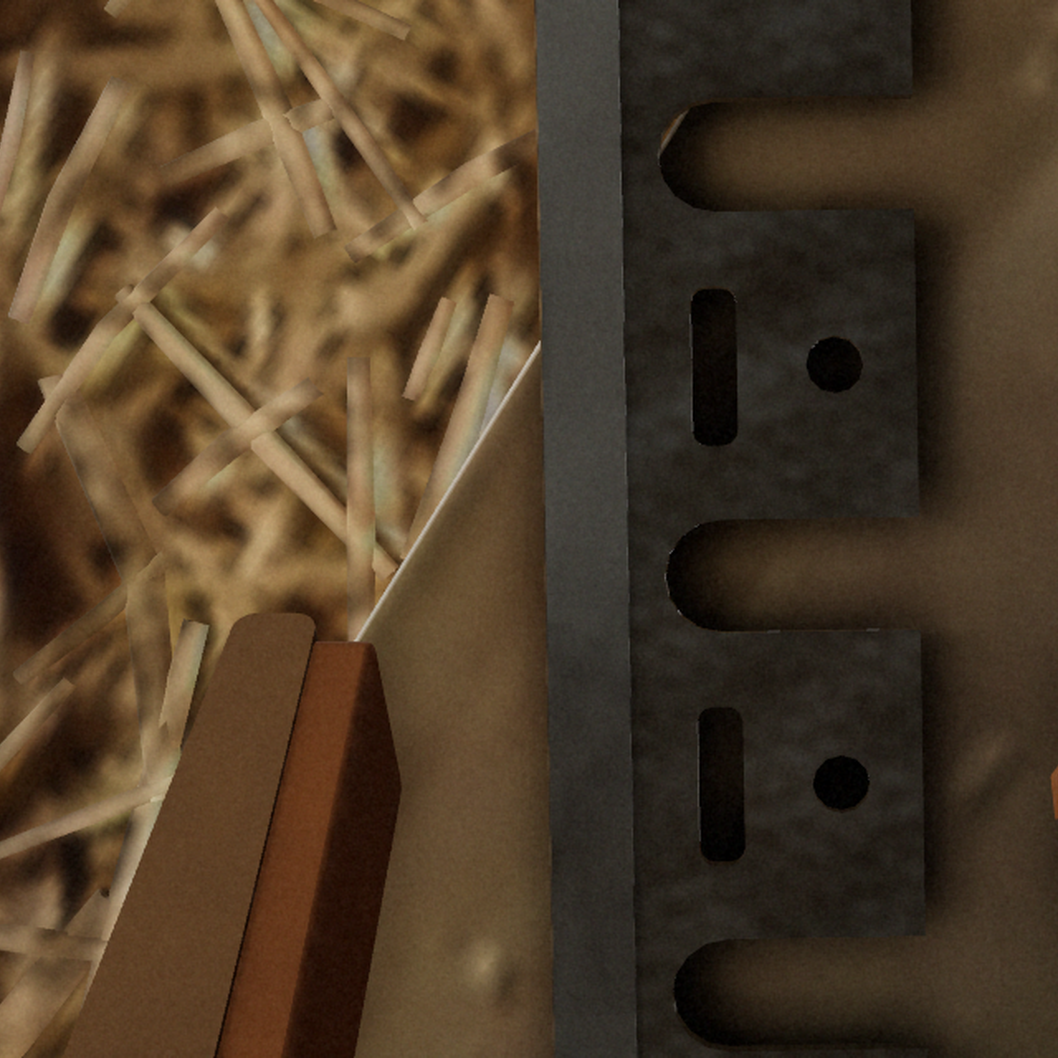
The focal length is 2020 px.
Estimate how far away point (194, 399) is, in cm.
19.9
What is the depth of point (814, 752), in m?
0.132
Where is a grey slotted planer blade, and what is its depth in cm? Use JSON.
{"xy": [620, 979], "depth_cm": 13.2}
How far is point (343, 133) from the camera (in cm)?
20.0
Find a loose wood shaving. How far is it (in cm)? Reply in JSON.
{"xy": [195, 635], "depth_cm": 19.8}
